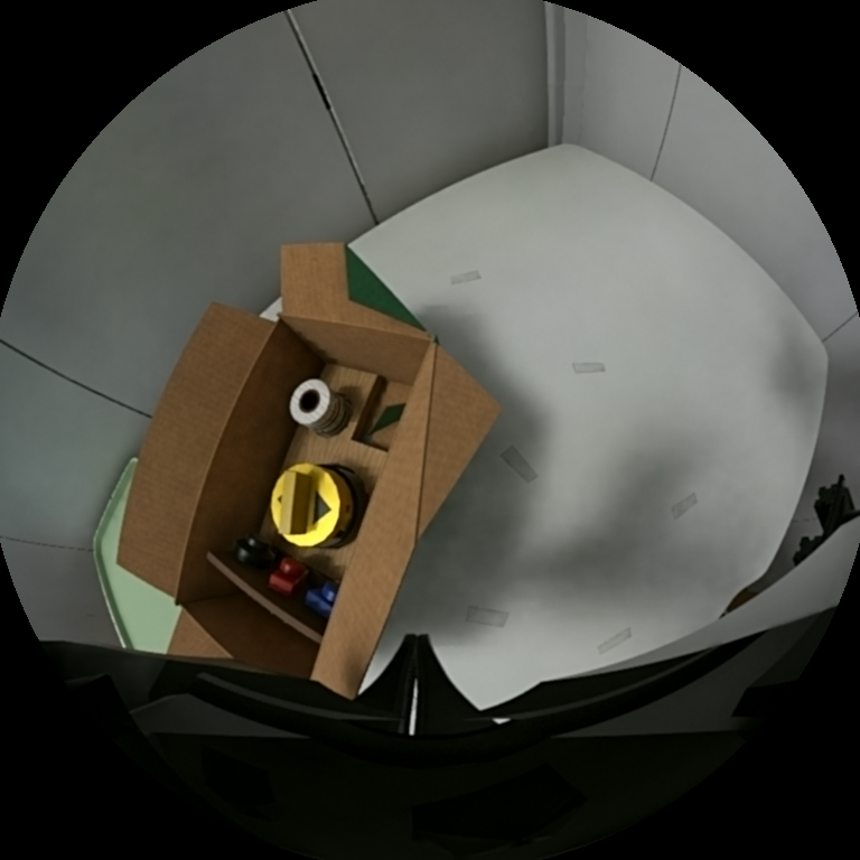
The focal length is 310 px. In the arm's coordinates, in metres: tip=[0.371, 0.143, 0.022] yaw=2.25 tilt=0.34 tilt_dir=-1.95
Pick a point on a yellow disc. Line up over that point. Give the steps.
Yellow disc: at (305, 501)
Spot straight below the gripper: (447, 590)
Gap right in the picture: about -0.084 m
Gap up in the picture: about 0.064 m
Picture right, in the arm's axes = (cos(yaw), sin(yaw)) = (cos(2.25), sin(2.25)) = (-0.628, 0.778)
Picture up, in the arm's axes = (-sin(yaw), cos(yaw)) = (-0.778, -0.628)
Move = gap right * picture right + gap up * picture up = -0.084 * (-0.628, 0.778) + 0.064 * (-0.778, -0.628) = (0.003, -0.106) m
Target = tip + move = (0.371, 0.143) + (0.003, -0.106) = (0.374, 0.037) m
Distance to move = sqrt(0.003^2 + (-0.106)^2) = 0.106 m
Lined up before moving (within 0.02 m)? 0.106 >= 0.02, so no
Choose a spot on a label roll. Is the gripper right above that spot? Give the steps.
Label roll: at (306, 405)
Spot straight below the gripper: (447, 590)
Gap right in the picture: about -0.100 m
Gap up in the picture: about 0.136 m
Picture right, in the arm's axes = (cos(yaw), sin(yaw)) = (cos(2.25), sin(2.25)) = (-0.628, 0.778)
Picture up, in the arm's axes = (-sin(yaw), cos(yaw)) = (-0.778, -0.628)
Move = gap right * picture right + gap up * picture up = -0.100 * (-0.628, 0.778) + 0.136 * (-0.778, -0.628) = (-0.043, -0.163) m
Target = tip + move = (0.371, 0.143) + (-0.043, -0.163) = (0.328, -0.020) m
Distance to move = sqrt((-0.043)^2 + (-0.163)^2) = 0.169 m
Lined up (within 0.02 m)? 0.169 >= 0.02, so no
